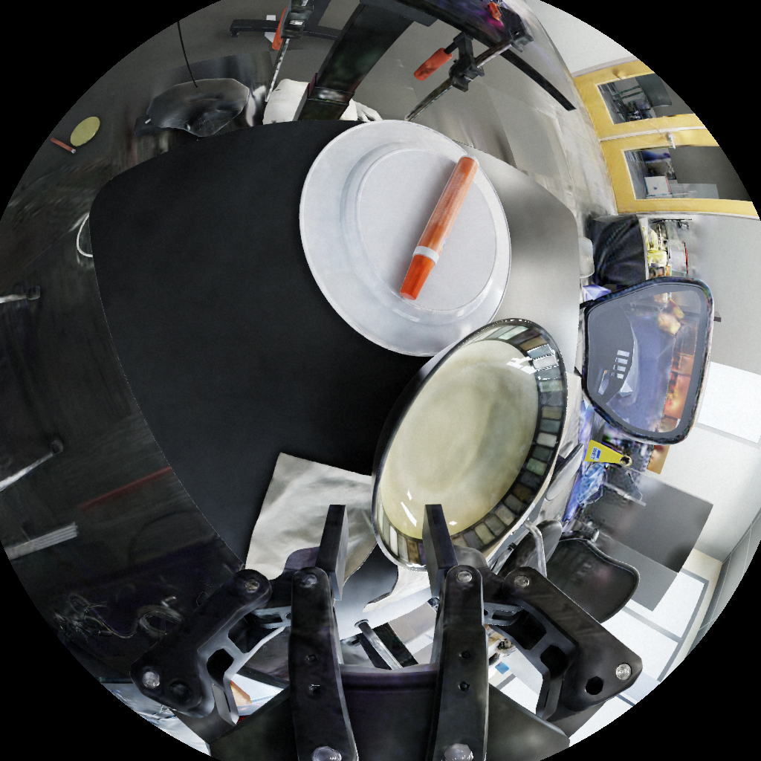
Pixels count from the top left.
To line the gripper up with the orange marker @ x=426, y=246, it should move 1.0 inches right and 5.2 inches up.
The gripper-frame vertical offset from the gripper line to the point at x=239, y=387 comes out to 1.9 inches up.
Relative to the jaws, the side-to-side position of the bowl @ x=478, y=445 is 3.5 inches right.
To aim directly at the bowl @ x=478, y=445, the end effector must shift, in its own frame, down.
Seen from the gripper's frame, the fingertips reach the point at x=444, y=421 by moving 1.9 inches right, 0.2 inches up and 4.1 inches forward.
